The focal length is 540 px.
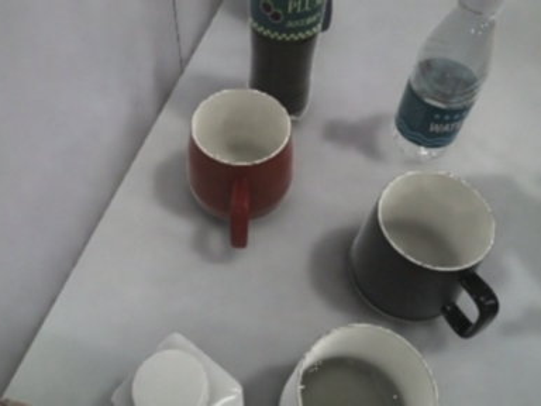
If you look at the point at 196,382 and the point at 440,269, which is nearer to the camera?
the point at 196,382

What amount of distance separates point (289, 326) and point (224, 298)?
0.056m

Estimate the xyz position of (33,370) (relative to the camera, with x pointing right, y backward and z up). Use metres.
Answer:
(-0.176, -0.399, -0.124)

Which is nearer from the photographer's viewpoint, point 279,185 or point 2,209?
point 2,209

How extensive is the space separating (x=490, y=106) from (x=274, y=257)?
287 mm

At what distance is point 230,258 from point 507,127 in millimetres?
313

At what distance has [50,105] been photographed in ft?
1.162

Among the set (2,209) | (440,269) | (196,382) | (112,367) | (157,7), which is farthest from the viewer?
(157,7)

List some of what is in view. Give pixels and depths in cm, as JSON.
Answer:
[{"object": "black cup", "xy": [436, 231], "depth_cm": 46.5}, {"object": "red cup", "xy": [219, 174], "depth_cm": 41.6}, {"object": "clear water bottle", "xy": [457, 42], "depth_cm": 40.9}]

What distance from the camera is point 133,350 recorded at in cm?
41.0

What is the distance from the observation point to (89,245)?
45.6 centimetres

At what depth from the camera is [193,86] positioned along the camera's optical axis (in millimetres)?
560

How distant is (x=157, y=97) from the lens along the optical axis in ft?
1.782

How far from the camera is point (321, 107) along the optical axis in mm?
553

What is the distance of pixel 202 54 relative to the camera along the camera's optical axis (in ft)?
1.922

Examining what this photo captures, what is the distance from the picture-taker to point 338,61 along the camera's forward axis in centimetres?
59.0

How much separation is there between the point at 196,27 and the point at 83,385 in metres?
0.397

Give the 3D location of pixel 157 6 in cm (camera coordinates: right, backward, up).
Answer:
(-10.2, -48.5, 17.6)
